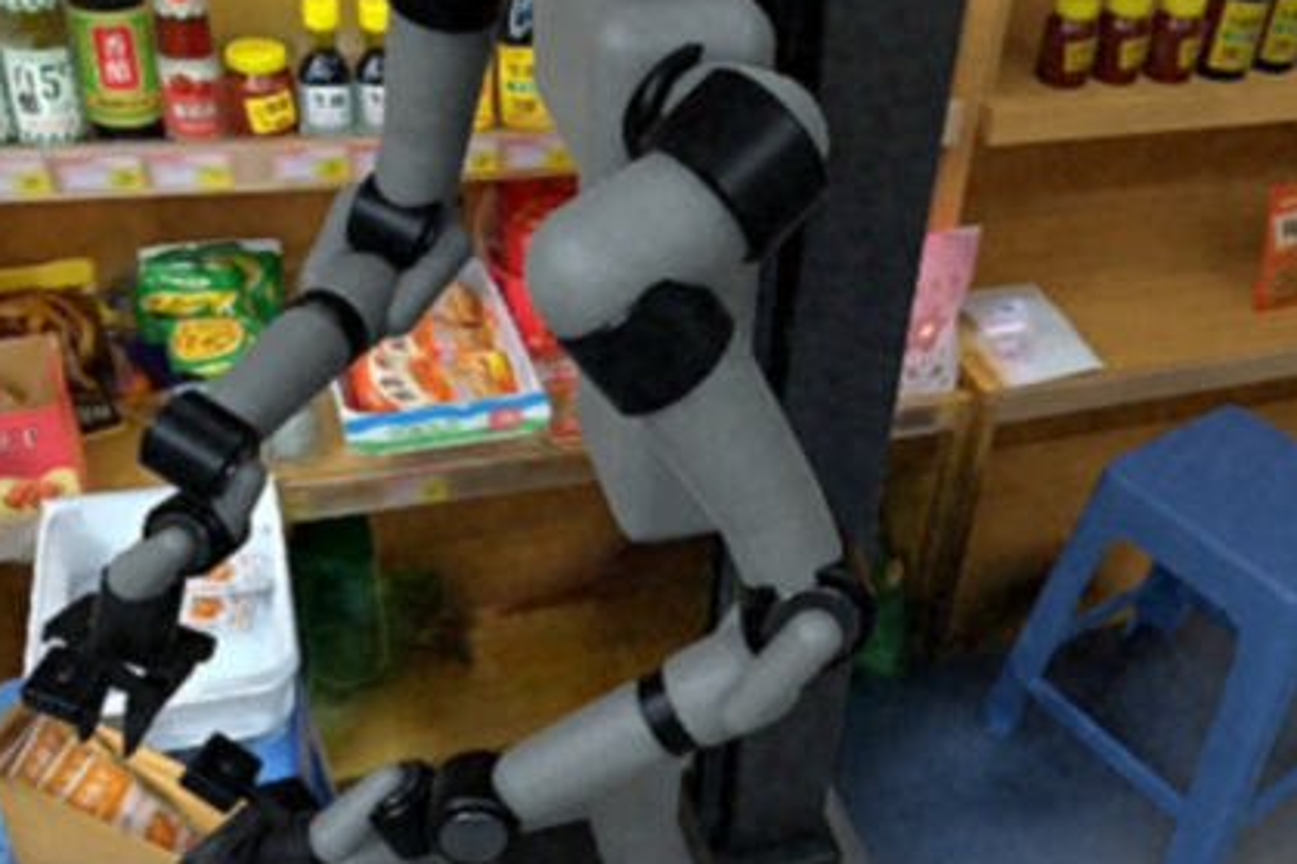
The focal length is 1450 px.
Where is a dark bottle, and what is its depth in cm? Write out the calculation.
Location: (131, 113)
Edge pixels: (71, 31), (148, 15)
Size in the image = sqrt((148 - 71)^2 + (31 - 15)^2) = 79 px
Physical size ≈ 6.7 cm
Distance from the camera = focal length * physical size / size in the image = 1450 * 6.7 / 79 = 123.0 cm
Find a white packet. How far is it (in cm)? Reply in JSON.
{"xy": [1013, 326], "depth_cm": 188.6}
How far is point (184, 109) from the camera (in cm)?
135.9
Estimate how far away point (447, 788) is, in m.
1.001
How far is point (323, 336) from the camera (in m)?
1.074
